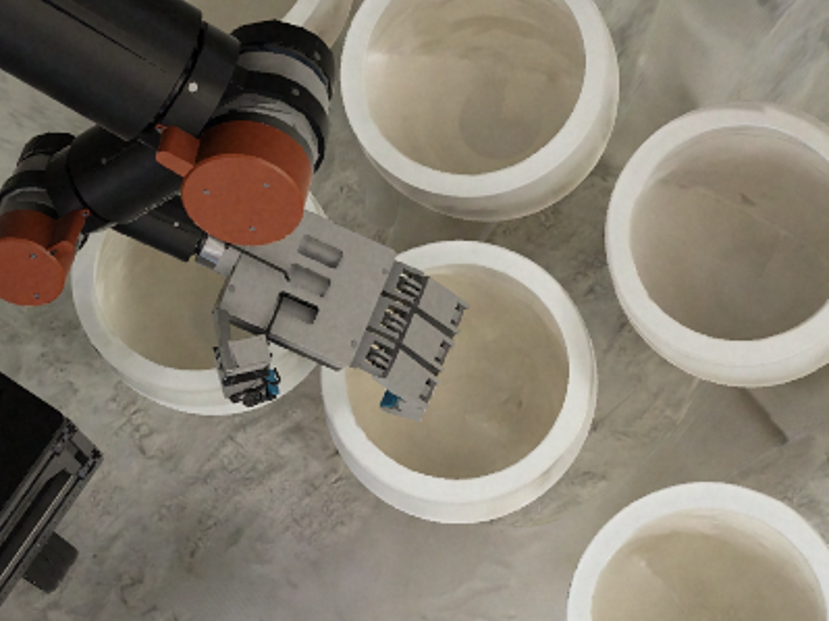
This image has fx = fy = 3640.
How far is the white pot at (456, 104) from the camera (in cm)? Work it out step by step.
Real size ≈ 23.2 cm
Opposite edges: (341, 81), (619, 81)
Apparent size = 619 - 341 = 278 px
Distance = focal length × real size / apparent size = 3640 × 23.2 / 278 = 303.8 cm
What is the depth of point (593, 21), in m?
3.023
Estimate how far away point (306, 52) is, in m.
2.609
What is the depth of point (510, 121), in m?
3.178
